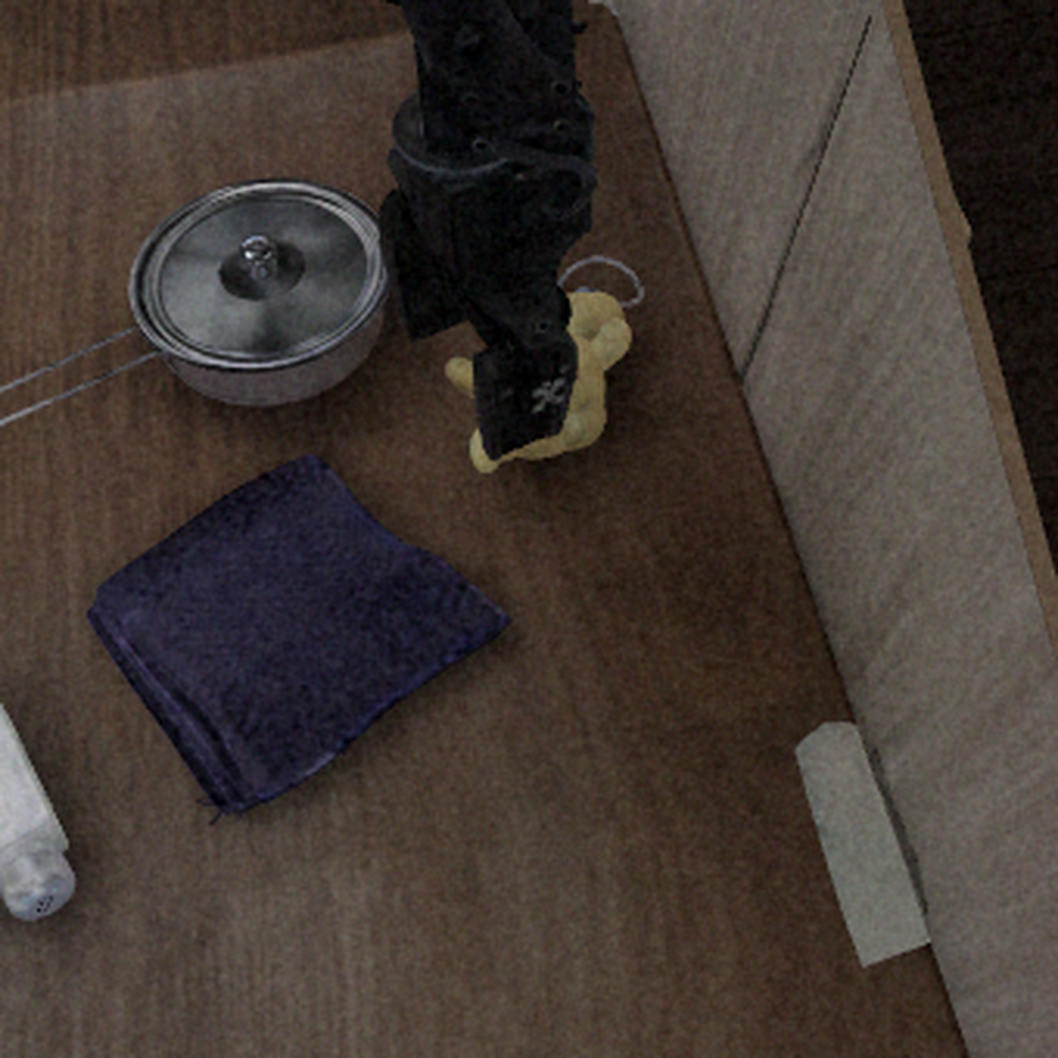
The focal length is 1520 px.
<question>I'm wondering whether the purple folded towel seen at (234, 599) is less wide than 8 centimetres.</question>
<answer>No</answer>
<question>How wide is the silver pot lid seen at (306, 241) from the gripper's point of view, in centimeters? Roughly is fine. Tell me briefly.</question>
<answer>Maybe 9 centimetres.</answer>
